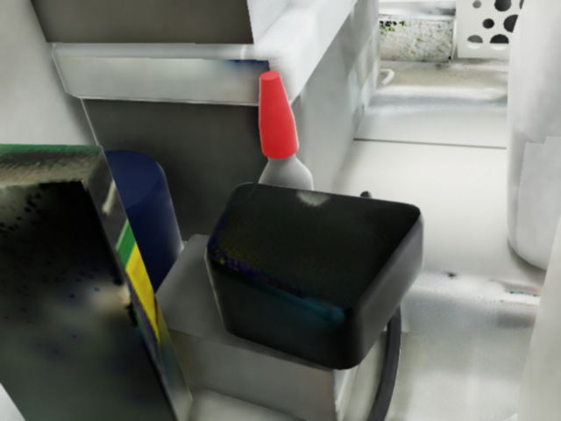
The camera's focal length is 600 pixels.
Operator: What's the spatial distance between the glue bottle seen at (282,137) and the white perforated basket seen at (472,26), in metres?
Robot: 0.29 metres.
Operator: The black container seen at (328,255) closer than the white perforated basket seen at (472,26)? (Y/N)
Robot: Y.
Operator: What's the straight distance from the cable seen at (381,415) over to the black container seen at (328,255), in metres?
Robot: 0.07 metres.
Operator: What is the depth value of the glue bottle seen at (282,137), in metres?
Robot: 0.25 metres.
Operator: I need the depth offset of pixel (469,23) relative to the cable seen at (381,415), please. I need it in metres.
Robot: 0.23 metres.
